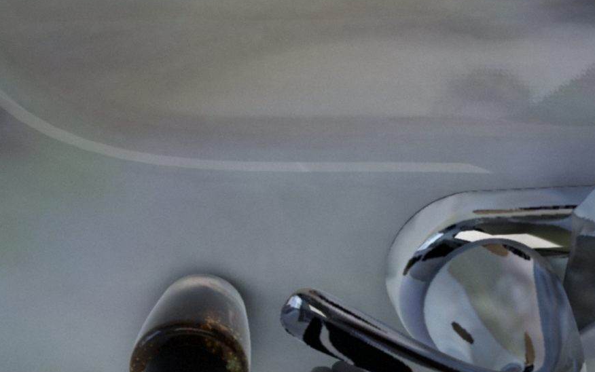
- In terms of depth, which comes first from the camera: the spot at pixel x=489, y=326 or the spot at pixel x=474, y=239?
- The spot at pixel x=489, y=326
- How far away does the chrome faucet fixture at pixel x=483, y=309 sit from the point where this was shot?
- 14.0 cm
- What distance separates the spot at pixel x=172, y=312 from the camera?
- 15.5 cm
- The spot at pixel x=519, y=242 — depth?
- 15.9 cm
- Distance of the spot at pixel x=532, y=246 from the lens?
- 15.9 cm
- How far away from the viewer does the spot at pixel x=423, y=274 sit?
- 16.2 cm
